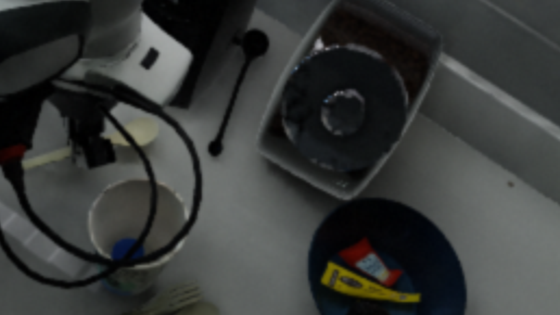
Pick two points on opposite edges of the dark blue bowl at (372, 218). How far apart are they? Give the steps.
Real size ≈ 16.6 cm
Edge pixels: (308, 281), (463, 281)
Apparent size = 463 - 308 = 155 px
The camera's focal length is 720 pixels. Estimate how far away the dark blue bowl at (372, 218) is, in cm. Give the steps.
Depth = focal length × real size / apparent size = 720 × 16.6 / 155 = 77.1 cm
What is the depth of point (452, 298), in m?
0.76
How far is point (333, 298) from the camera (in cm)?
77.5
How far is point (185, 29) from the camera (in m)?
0.75
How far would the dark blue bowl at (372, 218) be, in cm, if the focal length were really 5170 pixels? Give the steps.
Depth = focal length × real size / apparent size = 5170 × 16.6 / 155 = 553.7 cm
